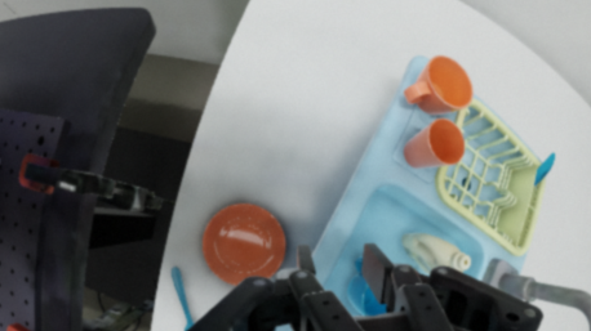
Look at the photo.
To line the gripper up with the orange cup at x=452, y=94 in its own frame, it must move 126 millimeters up.
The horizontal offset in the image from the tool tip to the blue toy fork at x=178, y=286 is 160 millimeters left.
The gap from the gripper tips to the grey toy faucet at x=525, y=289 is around 228 millimeters.
